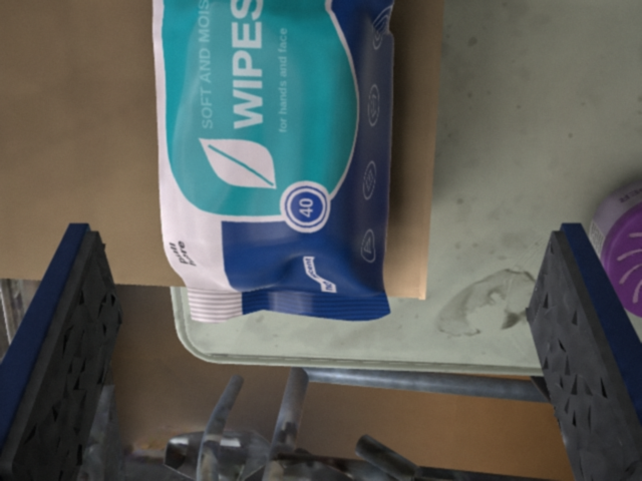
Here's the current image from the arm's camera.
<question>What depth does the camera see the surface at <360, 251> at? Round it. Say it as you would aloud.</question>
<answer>Twenty-two centimetres.</answer>
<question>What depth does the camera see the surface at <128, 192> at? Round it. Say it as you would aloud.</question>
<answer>Twenty-six centimetres.</answer>
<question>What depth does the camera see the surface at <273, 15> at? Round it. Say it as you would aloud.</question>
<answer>Eighteen centimetres.</answer>
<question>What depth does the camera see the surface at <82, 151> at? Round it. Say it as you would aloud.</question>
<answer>Twenty-six centimetres.</answer>
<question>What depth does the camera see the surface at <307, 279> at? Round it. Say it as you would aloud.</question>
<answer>Twenty-three centimetres.</answer>
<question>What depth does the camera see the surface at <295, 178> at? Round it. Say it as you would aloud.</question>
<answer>Twenty centimetres.</answer>
